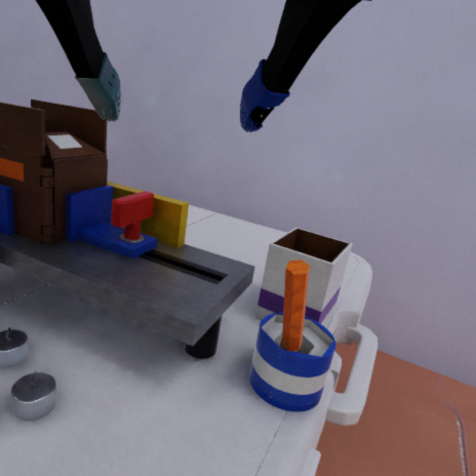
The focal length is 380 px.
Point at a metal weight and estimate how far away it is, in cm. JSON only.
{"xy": [9, 353], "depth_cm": 25.2}
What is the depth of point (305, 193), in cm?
71.5
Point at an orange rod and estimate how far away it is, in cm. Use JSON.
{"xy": [293, 324], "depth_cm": 23.5}
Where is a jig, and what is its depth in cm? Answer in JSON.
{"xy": [109, 243], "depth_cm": 30.7}
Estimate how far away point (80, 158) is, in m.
0.310
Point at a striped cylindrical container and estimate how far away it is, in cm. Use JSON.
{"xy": [301, 372], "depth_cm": 23.9}
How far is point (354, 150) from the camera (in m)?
0.654
